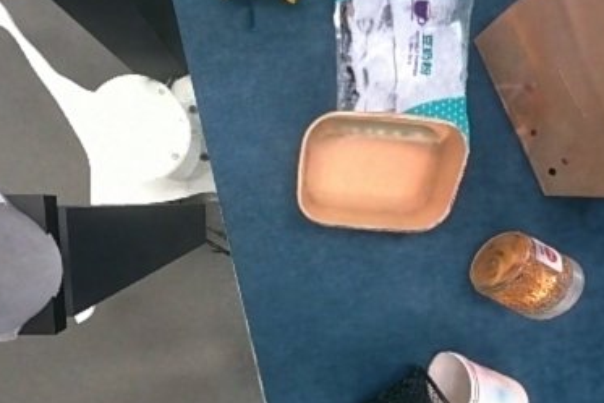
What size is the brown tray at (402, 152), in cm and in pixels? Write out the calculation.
Real span ≈ 16.7 cm
Edge pixels: (298, 164), (461, 178)
Span in pixels = √((461 − 298)² + (178 − 164)²) = 164 px
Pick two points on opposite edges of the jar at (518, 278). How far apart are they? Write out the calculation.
Real span ≈ 7.7 cm
Edge pixels: (505, 305), (537, 241)
Span in pixels = √((537 − 505)² + (305 − 241)²) = 72 px
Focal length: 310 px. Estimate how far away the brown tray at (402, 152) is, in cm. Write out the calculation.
Depth = focal length × real span ÷ span in pixels = 310 × 16.7 ÷ 164 = 31.6 cm
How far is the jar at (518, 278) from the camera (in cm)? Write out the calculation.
Depth = focal length × real span ÷ span in pixels = 310 × 7.7 ÷ 72 = 33.2 cm
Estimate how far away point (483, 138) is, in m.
0.374
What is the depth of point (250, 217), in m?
0.381
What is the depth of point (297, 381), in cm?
40.8
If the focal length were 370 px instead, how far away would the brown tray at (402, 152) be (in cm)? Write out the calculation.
Depth = focal length × real span ÷ span in pixels = 370 × 16.7 ÷ 164 = 37.7 cm
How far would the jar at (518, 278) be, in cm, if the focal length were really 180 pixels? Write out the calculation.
Depth = focal length × real span ÷ span in pixels = 180 × 7.7 ÷ 72 = 19.2 cm
